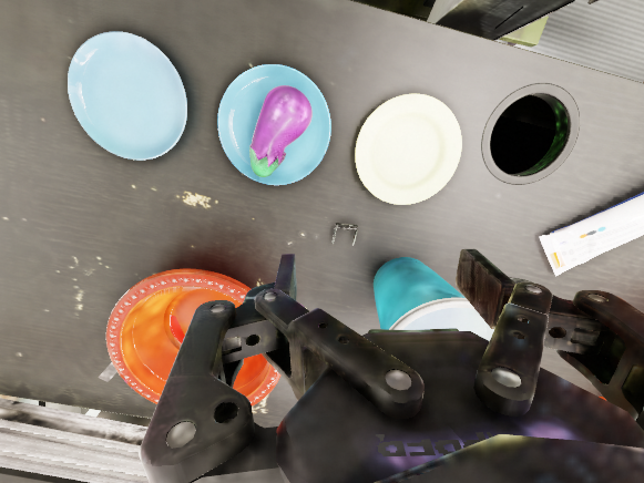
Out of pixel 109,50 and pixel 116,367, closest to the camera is pixel 109,50.
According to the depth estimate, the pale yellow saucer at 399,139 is 28.6cm from the camera.
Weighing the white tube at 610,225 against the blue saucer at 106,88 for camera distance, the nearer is the blue saucer.
